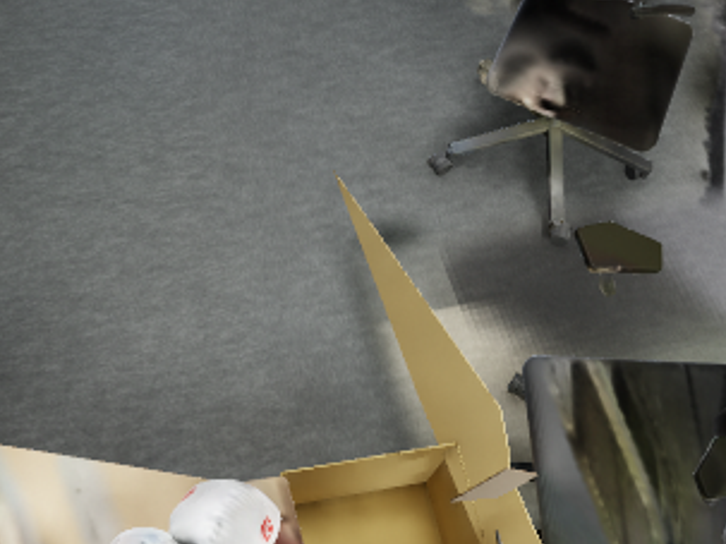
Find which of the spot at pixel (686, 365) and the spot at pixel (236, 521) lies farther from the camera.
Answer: The spot at pixel (686, 365)
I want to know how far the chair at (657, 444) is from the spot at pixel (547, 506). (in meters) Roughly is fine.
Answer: Around 0.3 m
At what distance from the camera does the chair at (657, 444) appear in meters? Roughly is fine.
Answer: Around 2.0 m
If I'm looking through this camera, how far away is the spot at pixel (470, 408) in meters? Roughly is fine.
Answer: Around 2.0 m
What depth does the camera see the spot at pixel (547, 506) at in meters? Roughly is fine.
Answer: Around 1.9 m
